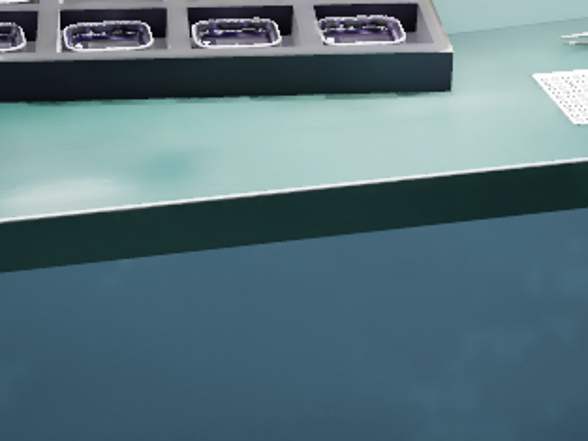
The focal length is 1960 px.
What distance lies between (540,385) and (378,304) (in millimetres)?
254

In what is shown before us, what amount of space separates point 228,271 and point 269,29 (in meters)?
1.29

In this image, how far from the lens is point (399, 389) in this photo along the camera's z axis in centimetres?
224.8

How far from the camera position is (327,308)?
2.41 meters

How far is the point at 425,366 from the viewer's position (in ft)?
7.52

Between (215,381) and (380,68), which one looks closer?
(380,68)

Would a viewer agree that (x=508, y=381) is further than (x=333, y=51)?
Yes

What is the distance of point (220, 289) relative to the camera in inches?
96.30

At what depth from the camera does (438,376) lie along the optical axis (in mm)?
2274

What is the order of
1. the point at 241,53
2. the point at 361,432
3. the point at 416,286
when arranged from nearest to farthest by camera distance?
the point at 241,53
the point at 361,432
the point at 416,286

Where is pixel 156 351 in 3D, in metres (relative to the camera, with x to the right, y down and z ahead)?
(-0.161, 0.155, 2.315)

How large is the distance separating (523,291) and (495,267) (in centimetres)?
6.9

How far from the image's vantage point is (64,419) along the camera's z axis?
2186 mm

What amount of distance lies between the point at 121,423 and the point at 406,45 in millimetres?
1099

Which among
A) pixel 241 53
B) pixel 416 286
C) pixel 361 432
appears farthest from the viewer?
pixel 416 286

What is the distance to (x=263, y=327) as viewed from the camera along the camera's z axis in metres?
2.37

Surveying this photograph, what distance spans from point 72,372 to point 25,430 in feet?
0.42

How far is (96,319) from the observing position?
2378 millimetres

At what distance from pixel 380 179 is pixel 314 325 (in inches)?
51.76

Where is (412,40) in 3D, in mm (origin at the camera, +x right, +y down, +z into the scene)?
(74, -113, 1224)

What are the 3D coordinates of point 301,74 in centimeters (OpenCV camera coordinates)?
(0.4, -8.6, 115.6)

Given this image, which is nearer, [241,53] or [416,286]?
[241,53]

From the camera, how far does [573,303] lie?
7.963 feet
